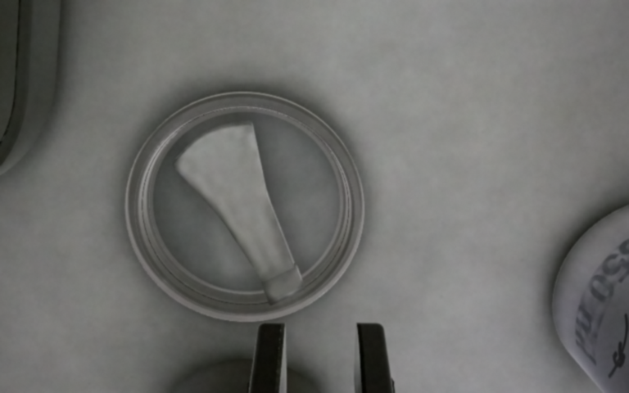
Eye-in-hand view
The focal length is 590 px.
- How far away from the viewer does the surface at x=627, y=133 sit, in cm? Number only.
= 24.3
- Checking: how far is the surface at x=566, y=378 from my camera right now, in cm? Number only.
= 27.8
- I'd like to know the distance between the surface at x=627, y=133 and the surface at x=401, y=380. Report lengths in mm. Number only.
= 145
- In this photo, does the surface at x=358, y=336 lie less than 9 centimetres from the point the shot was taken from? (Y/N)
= N
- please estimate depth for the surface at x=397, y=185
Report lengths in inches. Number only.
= 9.6
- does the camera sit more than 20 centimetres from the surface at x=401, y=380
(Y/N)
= Y
